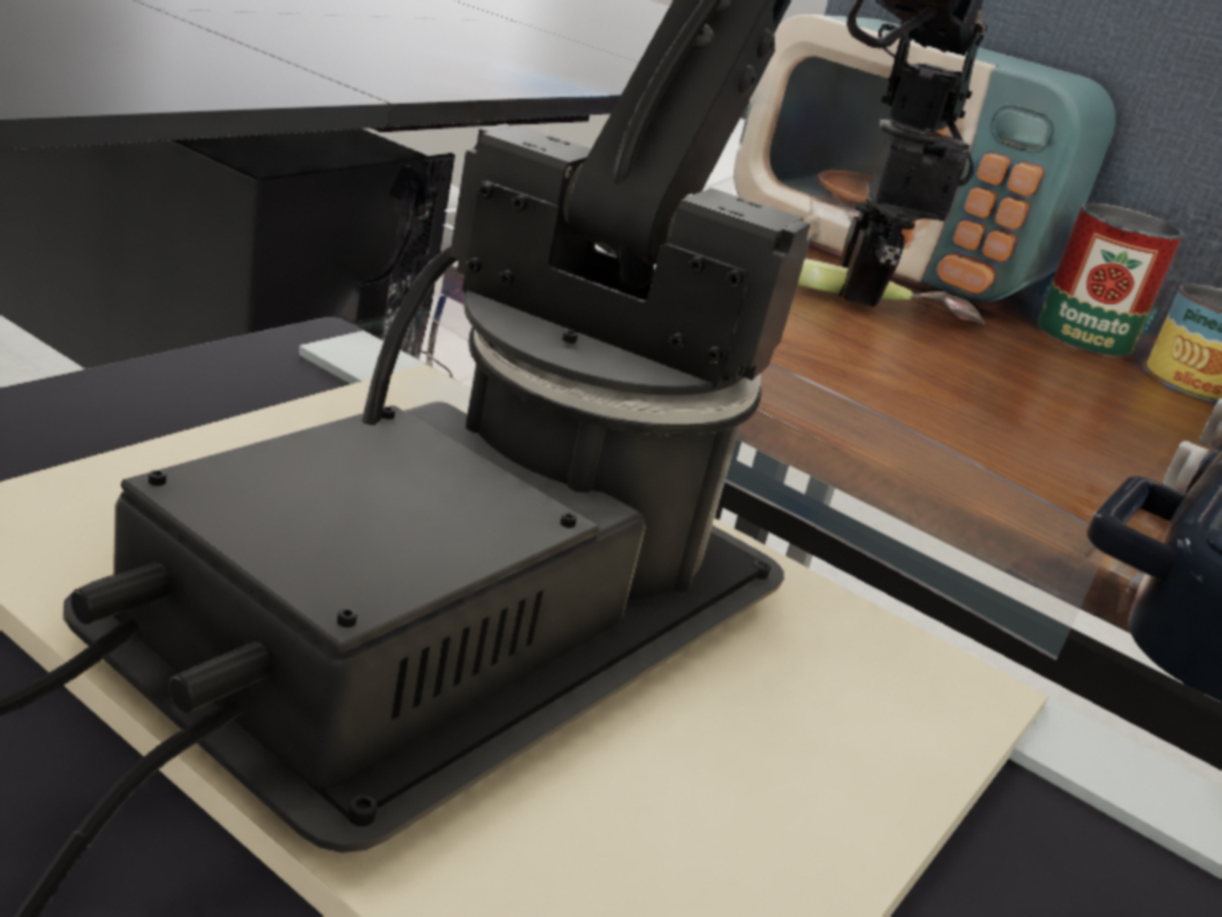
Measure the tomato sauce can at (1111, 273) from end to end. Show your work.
Actual span ≈ 8.0 cm
Opposite edges: (1082, 348), (1128, 231)
Span in the image = √((1128 − 1082)² + (348 − 231)²) = 126 px
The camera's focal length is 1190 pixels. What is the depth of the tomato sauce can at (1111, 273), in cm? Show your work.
Depth = focal length × actual span / span in the image = 1190 × 8.0 / 126 = 75.6 cm
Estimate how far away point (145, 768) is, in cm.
26.4
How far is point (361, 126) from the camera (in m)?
0.78
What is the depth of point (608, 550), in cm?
34.0
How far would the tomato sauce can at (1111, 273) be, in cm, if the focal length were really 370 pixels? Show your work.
Depth = focal length × actual span / span in the image = 370 × 8.0 / 126 = 23.5 cm
